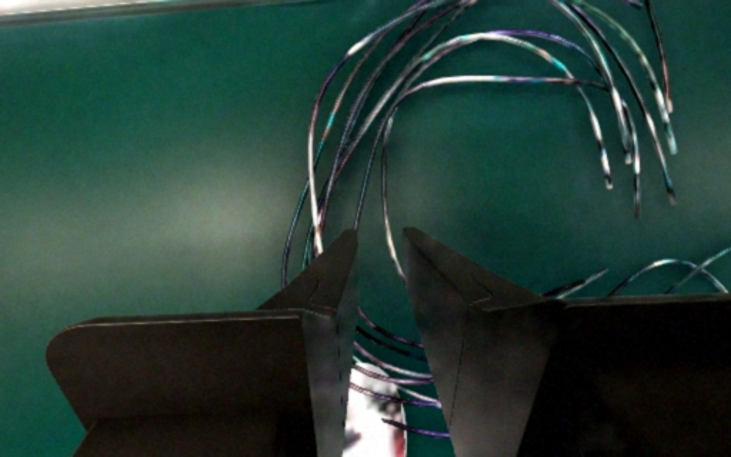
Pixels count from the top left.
The straight-line distance between the gripper tips and the thin curved strand at (471, 77) is 80 millimeters.
Right now, the spot at (329, 189) is 39 millimeters from the gripper tips.
The remaining forward travel before the fingers are even with the spot at (7, 20) is 74 millimeters.
Along the tool axis, the spot at (623, 129) sits beyond the tool tip by 39 millimeters.
Laterally, the spot at (7, 20) lies away from the gripper tips by 149 millimeters to the left.
The left-right offset of the spot at (623, 129) with respect to the end effector is 102 millimeters to the right.
